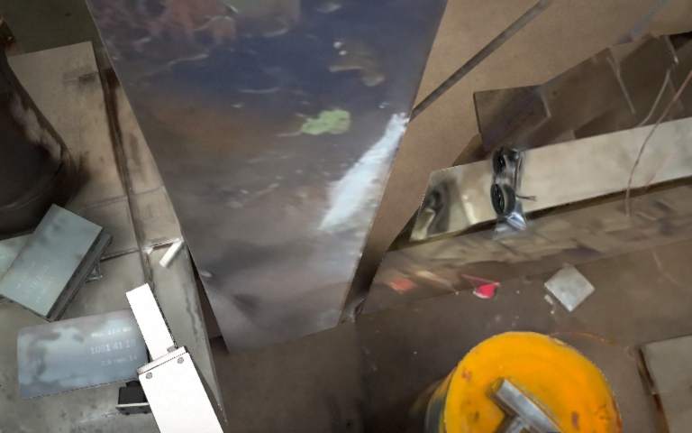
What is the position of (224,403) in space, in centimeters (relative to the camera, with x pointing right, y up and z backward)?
(-23.9, -36.8, -141.9)

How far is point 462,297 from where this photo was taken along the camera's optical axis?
153.4 cm

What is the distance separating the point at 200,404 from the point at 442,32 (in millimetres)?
1385

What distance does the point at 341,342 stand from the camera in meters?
1.480

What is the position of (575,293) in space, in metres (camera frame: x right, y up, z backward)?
(0.494, -0.166, -1.553)

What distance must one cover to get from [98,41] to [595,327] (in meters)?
1.178

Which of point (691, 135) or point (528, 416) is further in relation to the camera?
point (691, 135)

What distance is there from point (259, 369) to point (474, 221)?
0.578m

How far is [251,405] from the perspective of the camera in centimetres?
142.2

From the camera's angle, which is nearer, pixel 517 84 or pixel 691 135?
pixel 691 135

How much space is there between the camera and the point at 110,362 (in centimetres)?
64.9

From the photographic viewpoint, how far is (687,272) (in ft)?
5.237

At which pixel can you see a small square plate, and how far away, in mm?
[571, 296], 1550 mm

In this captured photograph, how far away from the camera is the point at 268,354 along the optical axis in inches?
57.43

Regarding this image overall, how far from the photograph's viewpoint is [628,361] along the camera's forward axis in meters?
1.515

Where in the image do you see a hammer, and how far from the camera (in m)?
(523, 415), 1.077 m

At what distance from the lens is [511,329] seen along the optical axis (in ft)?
4.982

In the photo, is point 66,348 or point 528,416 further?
point 528,416

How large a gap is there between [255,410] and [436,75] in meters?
0.874
